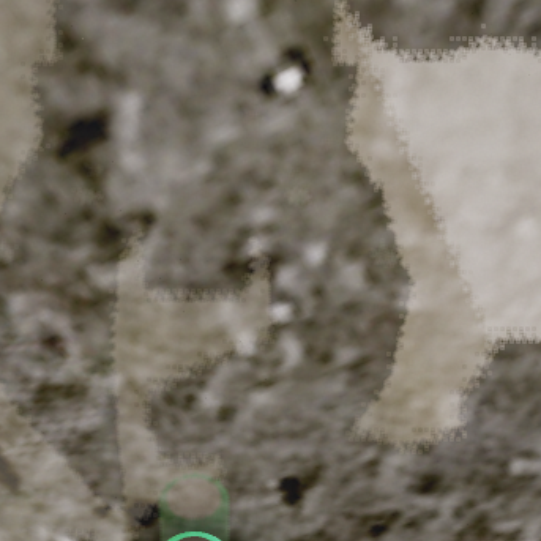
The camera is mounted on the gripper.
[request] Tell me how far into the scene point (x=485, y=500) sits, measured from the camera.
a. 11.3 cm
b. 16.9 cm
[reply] a
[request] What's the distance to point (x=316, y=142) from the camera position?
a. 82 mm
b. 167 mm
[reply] a
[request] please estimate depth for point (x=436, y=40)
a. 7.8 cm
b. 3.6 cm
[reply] a
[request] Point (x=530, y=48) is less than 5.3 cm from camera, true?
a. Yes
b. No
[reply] b
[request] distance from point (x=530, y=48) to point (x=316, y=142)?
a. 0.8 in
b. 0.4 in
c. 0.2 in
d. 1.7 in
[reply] a
